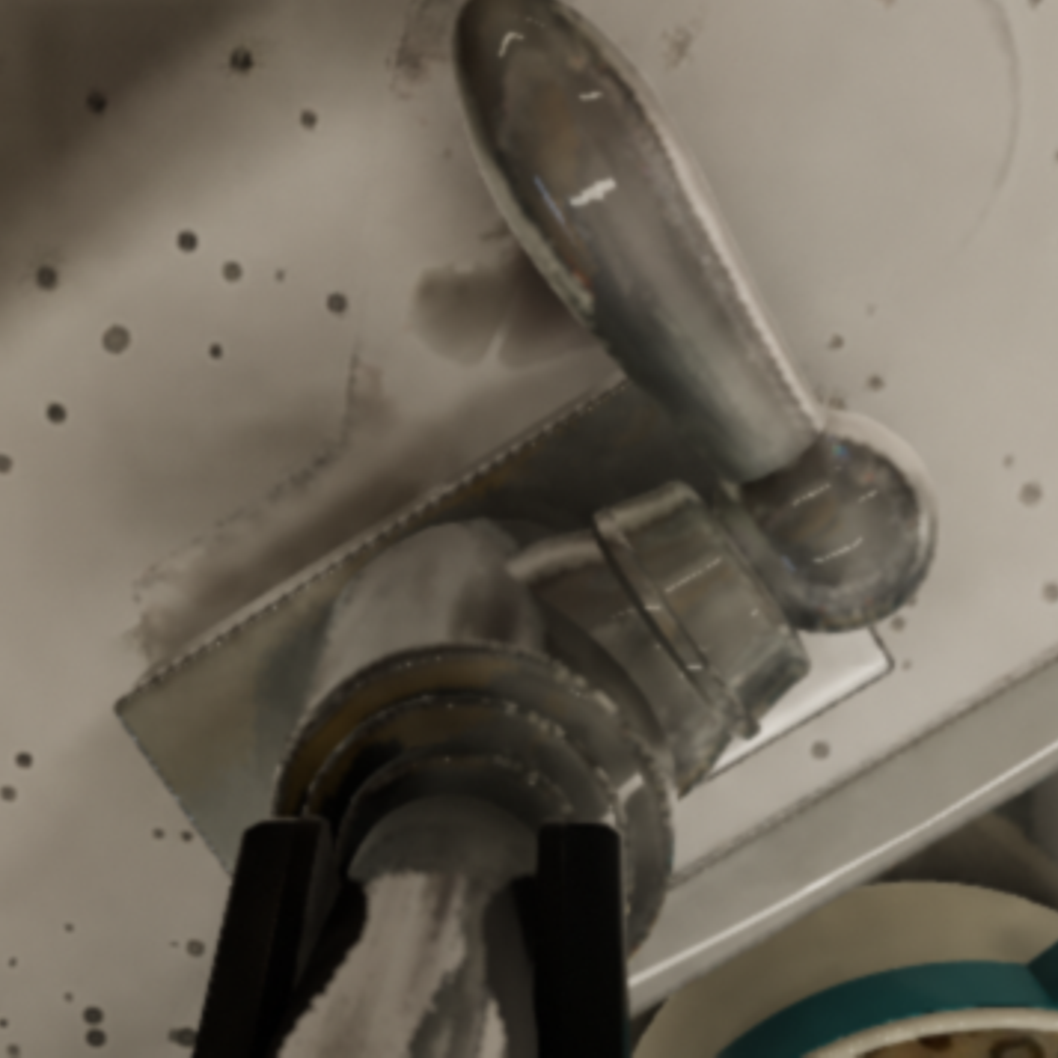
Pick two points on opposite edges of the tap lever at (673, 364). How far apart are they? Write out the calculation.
Actual size ≈ 7.0 cm
Opposite edges: (451, 54), (864, 629)
Size in the image = √((864 − 451)² + (629 − 54)²) = 708 px
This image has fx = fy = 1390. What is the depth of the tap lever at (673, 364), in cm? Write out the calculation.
Depth = focal length × actual size ÷ size in the image = 1390 × 7.0 ÷ 708 = 13.7 cm
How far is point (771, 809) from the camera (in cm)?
20.1
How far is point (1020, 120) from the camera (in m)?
0.18
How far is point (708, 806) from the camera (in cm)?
20.1
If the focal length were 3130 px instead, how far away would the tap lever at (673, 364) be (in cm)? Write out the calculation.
Depth = focal length × actual size ÷ size in the image = 3130 × 7.0 ÷ 708 = 30.9 cm
